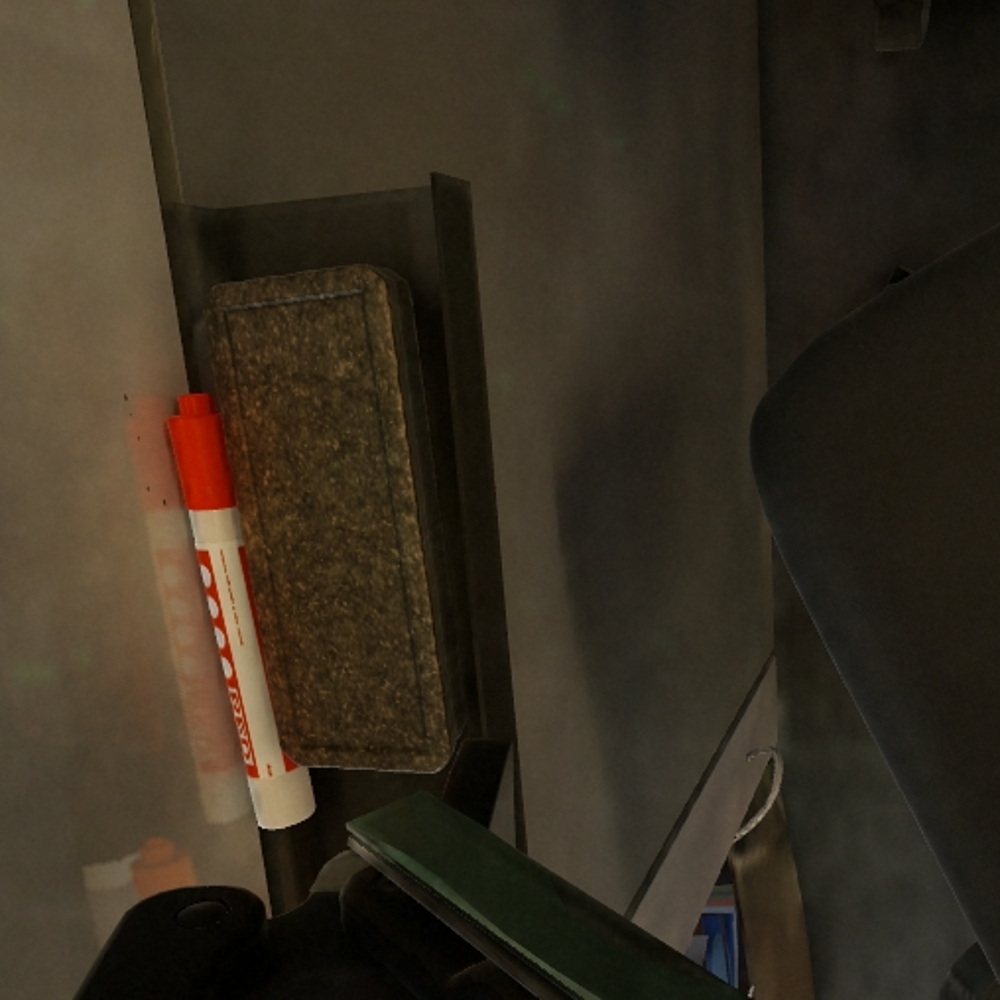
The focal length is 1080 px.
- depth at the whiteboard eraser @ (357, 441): 26.1 cm.
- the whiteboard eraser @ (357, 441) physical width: 5.1 cm.
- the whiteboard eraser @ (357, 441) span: 12.5 cm.
